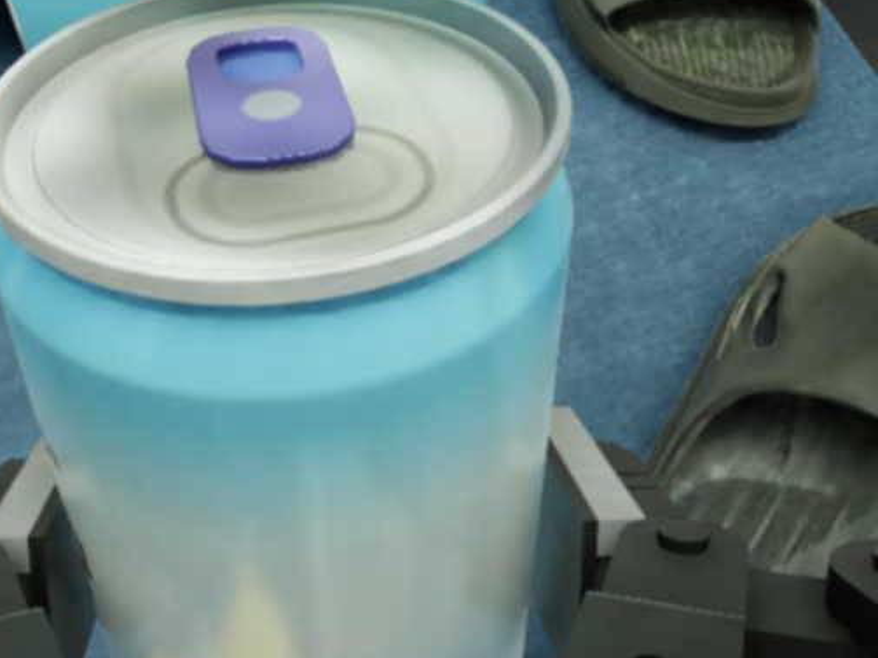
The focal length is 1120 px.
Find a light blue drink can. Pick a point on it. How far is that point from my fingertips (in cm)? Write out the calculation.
Where the fingertips would meet: pixel (312, 490), depth: about 15.0 cm
Light blue drink can: pixel (269, 554), depth: about 10.0 cm
Ahead = object depth - fingertip depth = 10.0 - 15.0 = -5.0 cm
Right of the fingertips: about -0.4 cm
Down from the fingertips: about -0.2 cm
Total distance = sqrt(ahead^2 + right^2 + down^2) = sqrt((-5.0)^2 + (-0.4)^2 + (-0.2)^2) = 5.0 cm
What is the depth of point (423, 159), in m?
0.097
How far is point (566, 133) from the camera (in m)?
0.094
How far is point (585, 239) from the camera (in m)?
0.450
